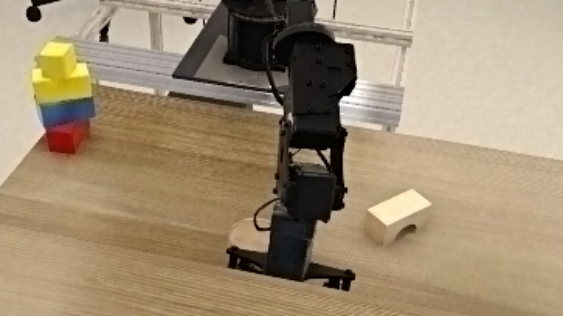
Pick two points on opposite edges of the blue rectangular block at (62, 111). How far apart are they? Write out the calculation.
Actual span: about 6.3 cm
Edges: (39, 116), (94, 106)
Span in the image = sqrt((94 - 39)^2 + (116 - 106)^2) = 56 px
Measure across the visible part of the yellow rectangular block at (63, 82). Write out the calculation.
Actual span: about 6.1 cm
Edges: (32, 86), (89, 79)
Span in the image = sqrt((89 - 32)^2 + (86 - 79)^2) = 57 px
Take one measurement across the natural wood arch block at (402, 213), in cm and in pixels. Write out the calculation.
Actual span: about 7.0 cm
Edges: (365, 232), (429, 201)
Span in the image = sqrt((429 - 365)^2 + (232 - 201)^2) = 71 px
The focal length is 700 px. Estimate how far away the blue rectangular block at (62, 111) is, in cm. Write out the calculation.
Distance = focal length * actual span / span in the image = 700 * 6.3 / 56 = 78.8 cm
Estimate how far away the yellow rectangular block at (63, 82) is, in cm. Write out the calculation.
Distance = focal length * actual span / span in the image = 700 * 6.1 / 57 = 74.9 cm
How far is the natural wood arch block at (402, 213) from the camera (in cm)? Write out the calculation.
Distance = focal length * actual span / span in the image = 700 * 7.0 / 71 = 69.0 cm
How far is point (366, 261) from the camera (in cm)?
67.7
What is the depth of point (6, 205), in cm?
73.2
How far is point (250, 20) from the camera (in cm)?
87.7
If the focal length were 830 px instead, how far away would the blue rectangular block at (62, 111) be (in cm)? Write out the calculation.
Distance = focal length * actual span / span in the image = 830 * 6.3 / 56 = 93.4 cm
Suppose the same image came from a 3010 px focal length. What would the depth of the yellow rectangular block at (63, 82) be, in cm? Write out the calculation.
Distance = focal length * actual span / span in the image = 3010 * 6.1 / 57 = 322.1 cm
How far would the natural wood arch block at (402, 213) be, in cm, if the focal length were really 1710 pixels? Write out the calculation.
Distance = focal length * actual span / span in the image = 1710 * 7.0 / 71 = 168.6 cm
